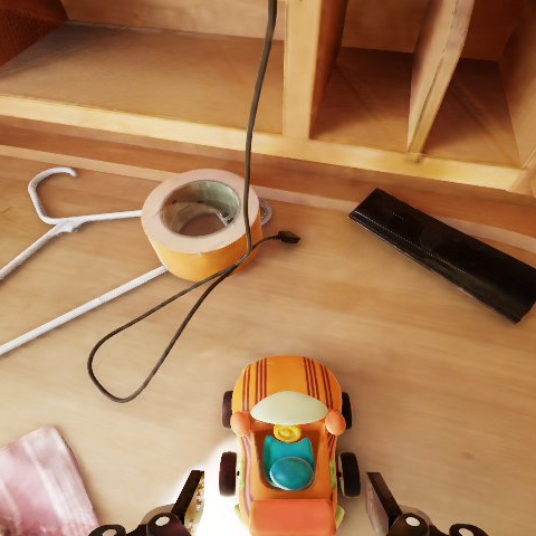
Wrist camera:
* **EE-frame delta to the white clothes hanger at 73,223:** 9.5 inches to the left / 7.0 inches up / 7.3 inches forward.
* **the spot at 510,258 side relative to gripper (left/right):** Right.
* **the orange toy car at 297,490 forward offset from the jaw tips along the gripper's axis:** 0.4 inches.
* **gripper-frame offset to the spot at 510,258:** 8.5 inches to the right / 5.2 inches up / 4.7 inches forward.
